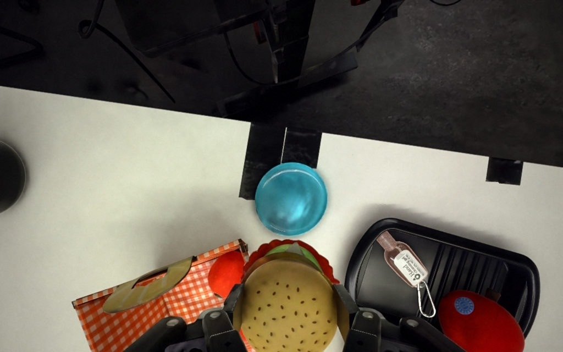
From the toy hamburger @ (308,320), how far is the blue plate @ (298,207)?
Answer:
Straight line: 18.7cm.
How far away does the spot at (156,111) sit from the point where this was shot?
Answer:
Estimated at 31.2cm.
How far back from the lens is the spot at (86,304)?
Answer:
The spot at (86,304) sits about 22.7cm away.
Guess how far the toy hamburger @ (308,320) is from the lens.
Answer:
Depth: 13.3cm.
